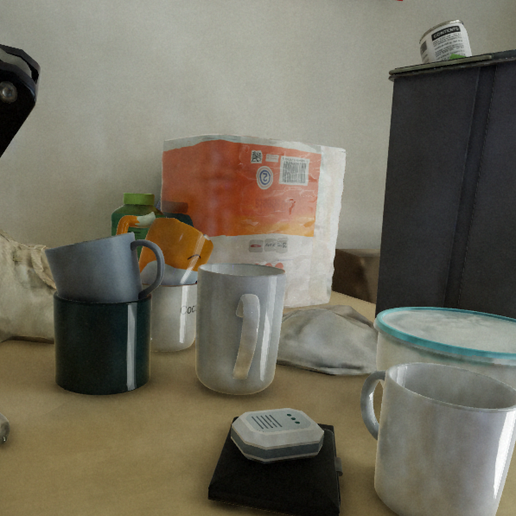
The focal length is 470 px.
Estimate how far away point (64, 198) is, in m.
0.986
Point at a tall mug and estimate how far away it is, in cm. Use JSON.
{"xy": [256, 307], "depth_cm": 39.8}
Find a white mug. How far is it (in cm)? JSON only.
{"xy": [440, 481], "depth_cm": 27.2}
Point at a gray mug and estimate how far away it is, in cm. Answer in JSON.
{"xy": [111, 281], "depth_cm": 43.6}
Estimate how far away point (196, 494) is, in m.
0.306
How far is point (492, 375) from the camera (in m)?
0.370
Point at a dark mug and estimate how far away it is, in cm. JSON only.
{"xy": [87, 331], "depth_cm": 43.5}
